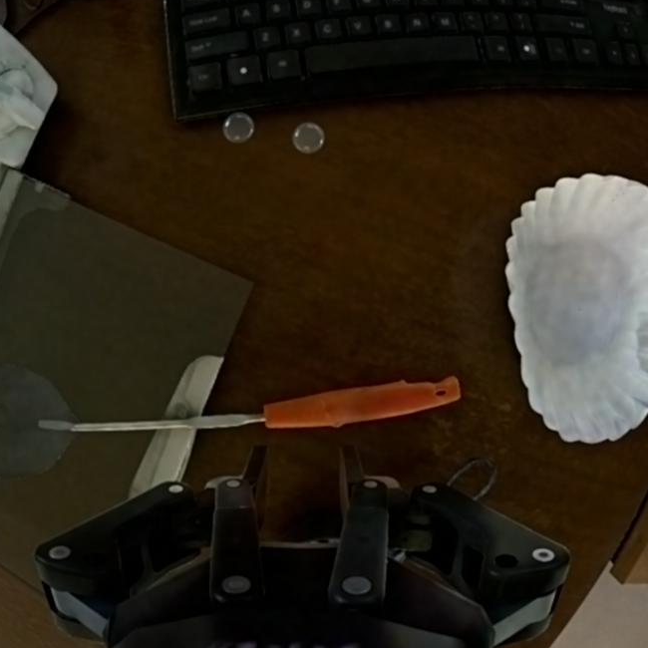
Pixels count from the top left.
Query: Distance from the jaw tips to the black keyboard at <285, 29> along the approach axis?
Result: 70 mm
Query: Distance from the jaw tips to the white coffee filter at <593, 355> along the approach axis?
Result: 82 mm
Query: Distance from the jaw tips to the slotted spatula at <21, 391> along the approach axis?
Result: 42 mm
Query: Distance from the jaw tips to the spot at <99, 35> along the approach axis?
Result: 86 mm
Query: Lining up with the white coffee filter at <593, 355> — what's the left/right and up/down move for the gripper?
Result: right by 193 mm, up by 26 mm
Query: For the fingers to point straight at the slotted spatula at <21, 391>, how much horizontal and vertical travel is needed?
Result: left by 168 mm, up by 12 mm
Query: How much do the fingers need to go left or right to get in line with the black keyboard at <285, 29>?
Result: left by 13 mm
